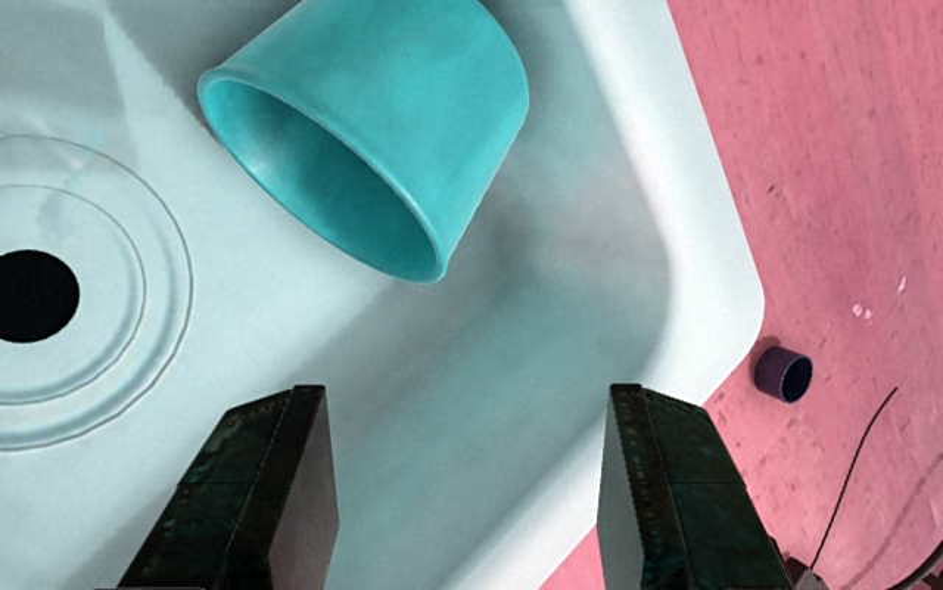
[INFO] the small dark purple cap at <793, 368> camera distance: 35.4 cm.
[INFO] estimated width of the small dark purple cap at <793, 368>: 2.6 cm.
[INFO] d(the small dark purple cap at <793, 368>, the teal cup at <364, 114>): 27.5 cm.
